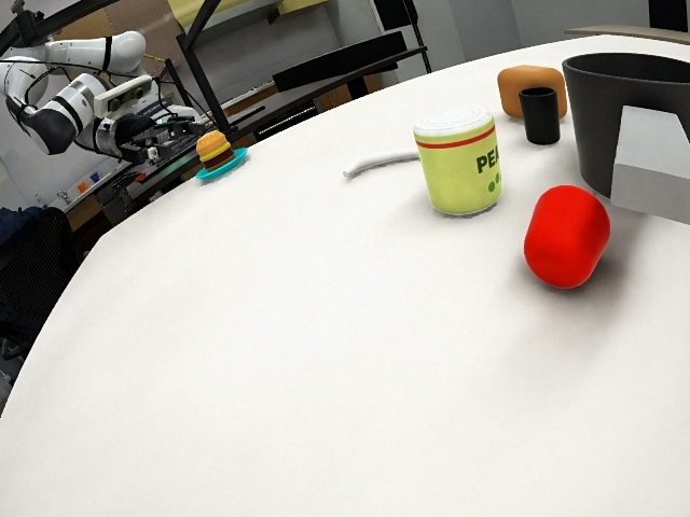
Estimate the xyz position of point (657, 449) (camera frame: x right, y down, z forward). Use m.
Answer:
(0.090, 0.055, 0.053)

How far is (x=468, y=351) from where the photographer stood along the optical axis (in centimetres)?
11.0

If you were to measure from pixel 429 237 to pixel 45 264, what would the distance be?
123.8 cm

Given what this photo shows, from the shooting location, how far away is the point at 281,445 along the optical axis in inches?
4.12

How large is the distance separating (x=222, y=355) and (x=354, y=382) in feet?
0.24

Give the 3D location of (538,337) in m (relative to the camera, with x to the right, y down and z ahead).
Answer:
(0.069, 0.028, 0.102)

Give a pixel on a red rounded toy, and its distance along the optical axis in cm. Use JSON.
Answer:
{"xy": [573, 221], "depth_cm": 9.6}

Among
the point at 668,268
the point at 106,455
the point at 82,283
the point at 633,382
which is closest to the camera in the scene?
the point at 633,382

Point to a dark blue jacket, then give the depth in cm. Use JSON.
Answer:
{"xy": [21, 221], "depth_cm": 59.8}

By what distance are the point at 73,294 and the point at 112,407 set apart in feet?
0.97

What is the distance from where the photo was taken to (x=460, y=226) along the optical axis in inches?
6.62

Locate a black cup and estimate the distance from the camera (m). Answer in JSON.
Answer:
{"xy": [543, 113], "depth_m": 0.188}

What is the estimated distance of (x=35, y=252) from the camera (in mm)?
753

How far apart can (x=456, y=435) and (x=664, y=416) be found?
69mm

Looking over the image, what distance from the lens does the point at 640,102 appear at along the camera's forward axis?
90 millimetres

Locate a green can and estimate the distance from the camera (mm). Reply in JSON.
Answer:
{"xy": [453, 185], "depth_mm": 162}

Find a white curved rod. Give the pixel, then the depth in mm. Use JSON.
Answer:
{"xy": [408, 153], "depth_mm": 255}

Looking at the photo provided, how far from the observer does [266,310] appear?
0.17 m

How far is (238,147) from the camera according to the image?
7.090 ft

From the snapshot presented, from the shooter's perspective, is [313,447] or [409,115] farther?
[409,115]

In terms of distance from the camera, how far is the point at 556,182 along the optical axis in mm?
167

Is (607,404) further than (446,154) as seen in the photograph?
No
